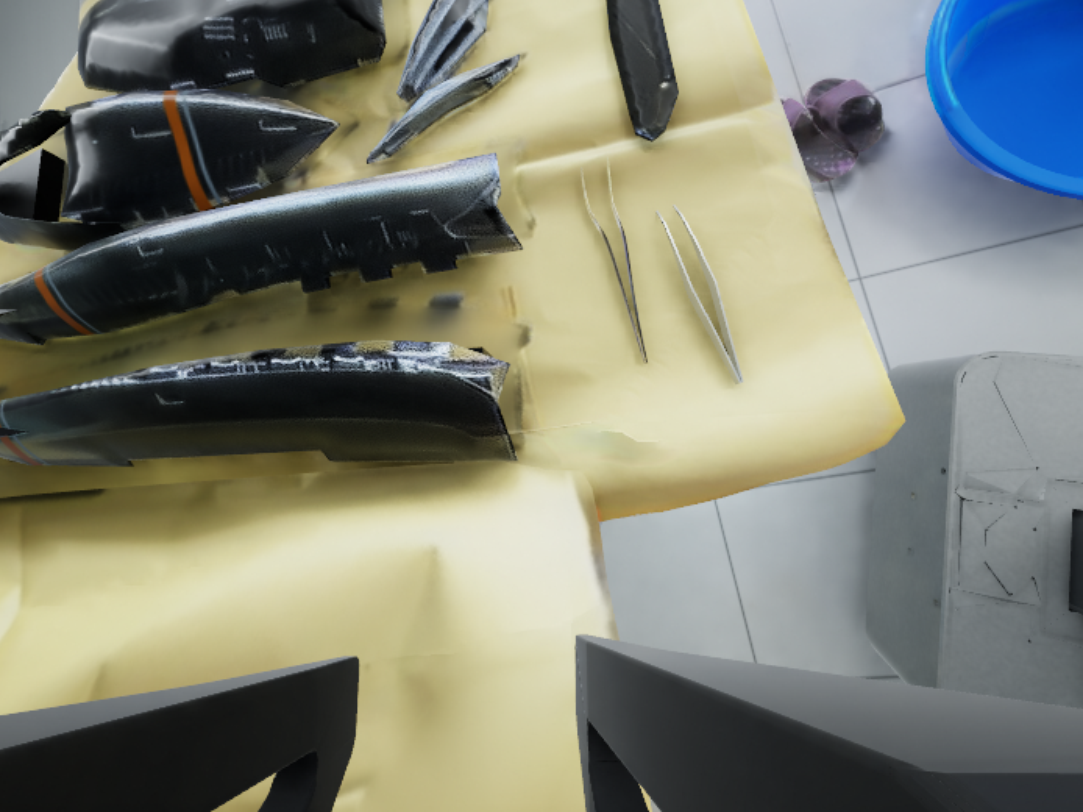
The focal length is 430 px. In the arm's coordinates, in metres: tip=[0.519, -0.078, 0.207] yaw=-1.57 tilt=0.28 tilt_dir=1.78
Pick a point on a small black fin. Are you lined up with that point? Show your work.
Small black fin: at (639, 0)
Where the gripper would land: (583, 501)
Offset right in the picture ≈ 0.033 m
Offset up in the picture ≈ 0.276 m
Picture right, in the arm's axes = (cos(yaw), sin(yaw)) = (cos(-1.57), sin(-1.57)) = (0.001, -1.000)
Picture up, in the arm's axes = (-sin(yaw), cos(yaw)) = (1.000, 0.001)
Move = offset right × picture right + offset up × picture up = 0.033 × (0.001, -1.000) + 0.276 × (1.000, 0.001) = (0.276, -0.033) m
New position = tip + move = (0.519, -0.078) + (0.276, -0.033) = (0.795, -0.111) m
Distance to move = √(0.276² + (-0.033)²) = 0.278 m
Lined up (within 0.02 m)? 0.278 ≥ 0.02, so no
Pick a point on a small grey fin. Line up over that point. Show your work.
Small grey fin: at (462, 83)
Where the gripper would land: (583, 501)
Offset right in the picture ≈ -0.066 m
Offset up in the picture ≈ 0.231 m
Picture right, in the arm's axes = (cos(yaw), sin(yaw)) = (cos(-1.57), sin(-1.57)) = (0.001, -1.000)
Picture up, in the arm's axes = (-sin(yaw), cos(yaw)) = (1.000, 0.001)
Move = offset right × picture right + offset up × picture up = -0.066 × (0.001, -1.000) + 0.231 × (1.000, 0.001) = (0.231, 0.066) m
New position = tip + move = (0.519, -0.078) + (0.231, 0.066) = (0.750, -0.012) m
Distance to move = √(0.231² + 0.066²) = 0.240 m
Lined up to begin with (within 0.02 m)? 0.240 ≥ 0.02, so no
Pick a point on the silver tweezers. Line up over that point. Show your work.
Silver tweezers: at (729, 361)
Where the gripper would land: (583, 501)
Offset right in the picture ≈ 0.069 m
Offset up in the picture ≈ 0.067 m
Picture right, in the arm's axes = (cos(yaw), sin(yaw)) = (cos(-1.57), sin(-1.57)) = (0.001, -1.000)
Picture up, in the arm's axes = (-sin(yaw), cos(yaw)) = (1.000, 0.001)
Move = offset right × picture right + offset up × picture up = 0.069 × (0.001, -1.000) + 0.067 × (1.000, 0.001) = (0.067, -0.069) m
New position = tip + move = (0.519, -0.078) + (0.067, -0.069) = (0.586, -0.147) m
Distance to move = √(0.067² + (-0.069)²) = 0.096 m
Lined up to begin with (within 0.02 m)? 0.096 ≥ 0.02, so no
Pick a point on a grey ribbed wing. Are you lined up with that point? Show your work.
Grey ribbed wing: at (436, 35)
Where the gripper would land: (583, 501)
Offset right in the picture ≈ -0.083 m
Offset up in the picture ≈ 0.264 m
Picture right, in the arm's axes = (cos(yaw), sin(yaw)) = (cos(-1.57), sin(-1.57)) = (0.001, -1.000)
Picture up, in the arm's axes = (-sin(yaw), cos(yaw)) = (1.000, 0.001)
Move = offset right × picture right + offset up × picture up = -0.083 × (0.001, -1.000) + 0.264 × (1.000, 0.001) = (0.264, 0.083) m
New position = tip + move = (0.519, -0.078) + (0.264, 0.083) = (0.783, 0.005) m
Distance to move = √(0.264² + 0.083²) = 0.277 m
Lined up (within 0.02 m)? 0.277 ≥ 0.02, so no
